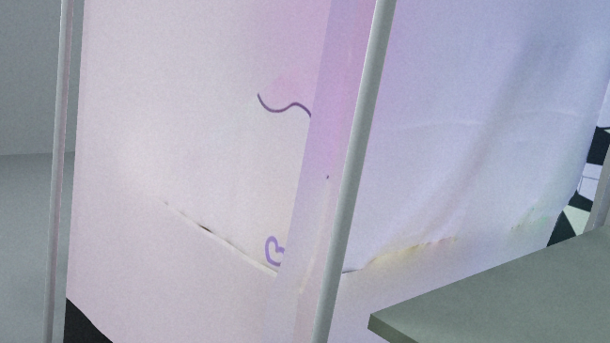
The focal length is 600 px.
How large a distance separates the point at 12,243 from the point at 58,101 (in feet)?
4.625

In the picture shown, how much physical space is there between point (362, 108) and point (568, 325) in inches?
20.21

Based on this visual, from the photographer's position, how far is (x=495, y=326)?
0.905 meters

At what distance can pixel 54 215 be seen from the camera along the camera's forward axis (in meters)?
1.431

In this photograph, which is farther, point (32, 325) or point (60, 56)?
point (32, 325)

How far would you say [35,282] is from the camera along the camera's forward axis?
7.371 ft

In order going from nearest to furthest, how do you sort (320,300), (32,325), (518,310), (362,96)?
(362,96) < (320,300) < (518,310) < (32,325)

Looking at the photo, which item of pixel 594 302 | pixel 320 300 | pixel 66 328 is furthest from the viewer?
pixel 66 328

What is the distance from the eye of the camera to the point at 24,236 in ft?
8.534

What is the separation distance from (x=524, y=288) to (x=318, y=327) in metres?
0.440

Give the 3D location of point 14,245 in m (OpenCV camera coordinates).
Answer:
(-1.203, 0.307, 2.501)

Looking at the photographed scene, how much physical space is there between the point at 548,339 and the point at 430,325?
0.183 metres

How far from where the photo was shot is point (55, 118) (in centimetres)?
137.0

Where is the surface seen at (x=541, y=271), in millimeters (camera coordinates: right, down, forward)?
(456, 192, 1163)

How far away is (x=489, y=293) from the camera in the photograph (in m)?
1.018

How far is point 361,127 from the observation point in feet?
2.460

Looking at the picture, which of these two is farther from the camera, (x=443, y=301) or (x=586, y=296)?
(x=586, y=296)

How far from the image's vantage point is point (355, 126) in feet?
2.471

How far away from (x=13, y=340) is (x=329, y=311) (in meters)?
1.465

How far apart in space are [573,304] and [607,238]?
1.630 feet

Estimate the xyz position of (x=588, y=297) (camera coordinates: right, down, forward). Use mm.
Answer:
(506, 224, 1076)

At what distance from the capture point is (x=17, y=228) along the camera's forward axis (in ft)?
8.726
